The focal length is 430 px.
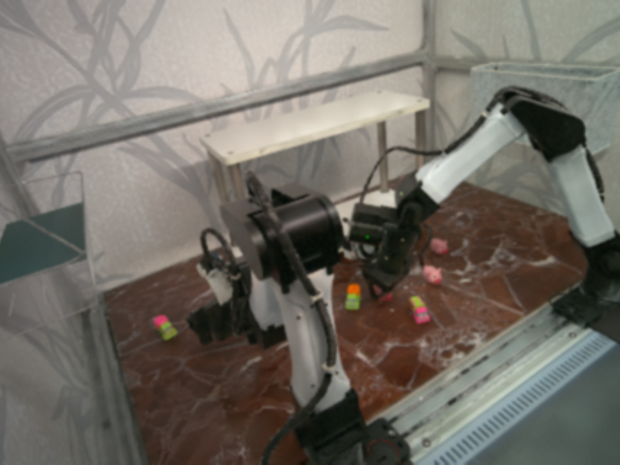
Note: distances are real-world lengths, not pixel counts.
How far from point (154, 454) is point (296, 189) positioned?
1.642 ft

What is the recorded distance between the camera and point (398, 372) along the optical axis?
2.446ft

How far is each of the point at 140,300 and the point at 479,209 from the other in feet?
3.078

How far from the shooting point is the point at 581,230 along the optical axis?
0.735 m

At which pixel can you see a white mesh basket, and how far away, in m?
(597, 148), 0.963 m

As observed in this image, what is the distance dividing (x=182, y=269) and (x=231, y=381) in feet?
1.466

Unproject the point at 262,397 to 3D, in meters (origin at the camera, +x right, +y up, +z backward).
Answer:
(-0.083, -0.286, -0.743)

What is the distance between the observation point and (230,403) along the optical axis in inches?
29.20

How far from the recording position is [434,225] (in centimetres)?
116.2

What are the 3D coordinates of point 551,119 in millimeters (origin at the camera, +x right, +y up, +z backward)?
(360, 168, -629)

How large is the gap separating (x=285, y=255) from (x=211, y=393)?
476 millimetres

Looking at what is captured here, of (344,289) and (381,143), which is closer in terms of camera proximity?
(344,289)

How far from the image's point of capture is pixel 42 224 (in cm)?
64.1

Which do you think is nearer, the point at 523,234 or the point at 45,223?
the point at 45,223

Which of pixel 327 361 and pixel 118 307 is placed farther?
pixel 118 307

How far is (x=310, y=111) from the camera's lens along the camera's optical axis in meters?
1.021

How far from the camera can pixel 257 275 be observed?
0.424m

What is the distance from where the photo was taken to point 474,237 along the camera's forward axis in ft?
3.558
